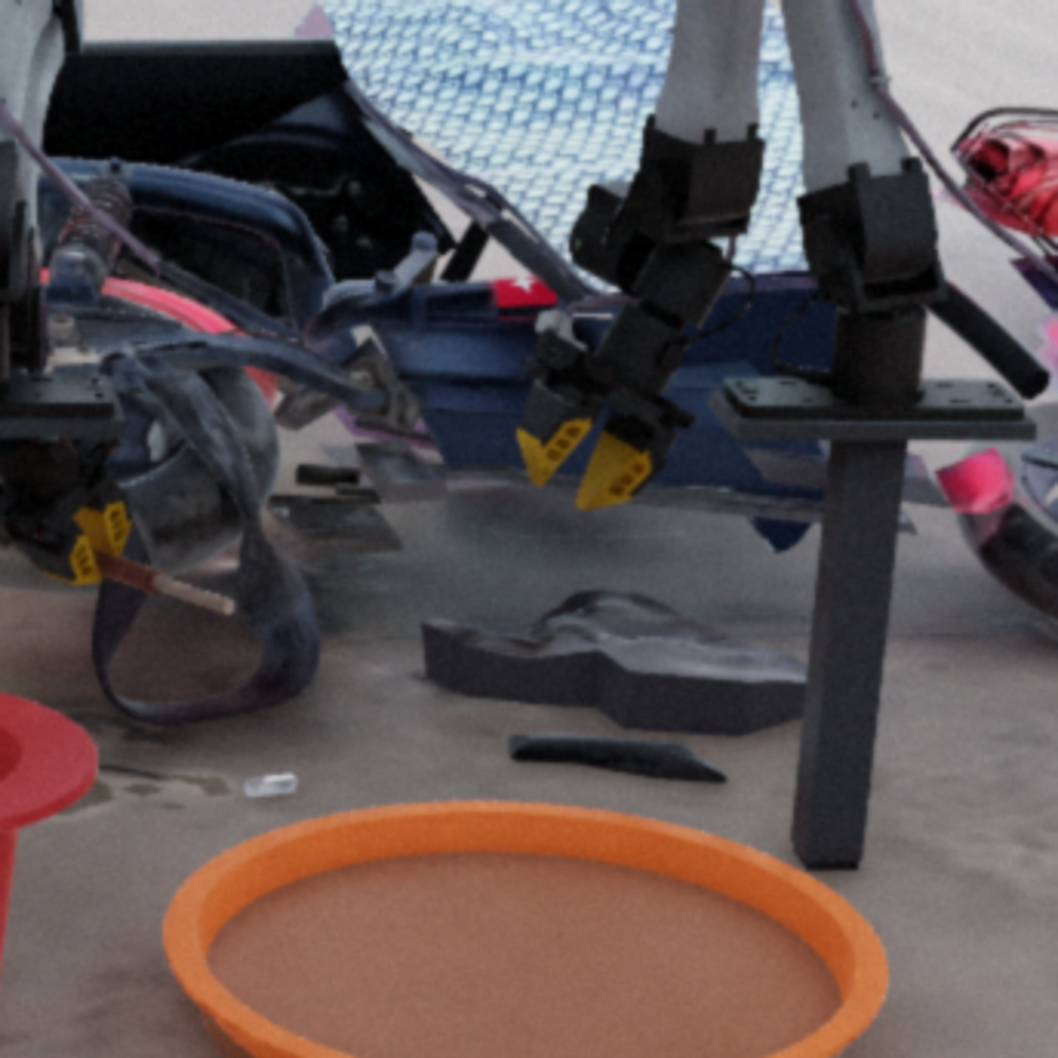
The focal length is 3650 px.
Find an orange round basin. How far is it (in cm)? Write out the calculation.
Location: (447, 1041)
Endpoints: (169, 966), (885, 997)
Size in pixels = √((885 - 169)² + (997 - 966)²) = 717 px
Real size ≈ 44.8 cm
Distance from the camera = focal length · real size / size in pixels = 3650 · 44.8 / 717 = 228.1 cm
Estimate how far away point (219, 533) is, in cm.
281.3
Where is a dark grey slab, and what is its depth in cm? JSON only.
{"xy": [656, 684], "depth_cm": 282.8}
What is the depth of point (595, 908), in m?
2.455
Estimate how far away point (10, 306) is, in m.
2.452
